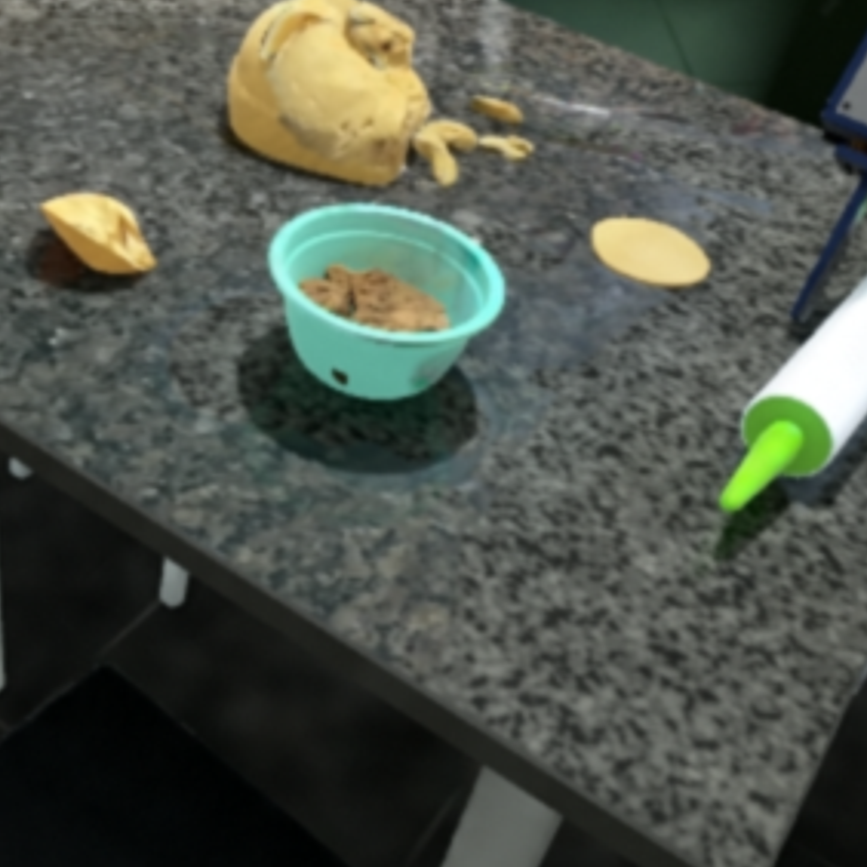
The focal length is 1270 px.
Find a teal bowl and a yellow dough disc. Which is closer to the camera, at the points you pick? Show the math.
Teal bowl: pixel (481, 284), depth ≈ 65.0 cm
Yellow dough disc: pixel (653, 256), depth ≈ 79.6 cm
Compare the depths: 65.0 < 79.6
Answer: teal bowl
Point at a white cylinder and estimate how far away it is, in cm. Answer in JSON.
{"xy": [862, 336], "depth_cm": 67.7}
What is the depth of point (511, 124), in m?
0.914
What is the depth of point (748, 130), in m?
0.966
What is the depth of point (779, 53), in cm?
220.9
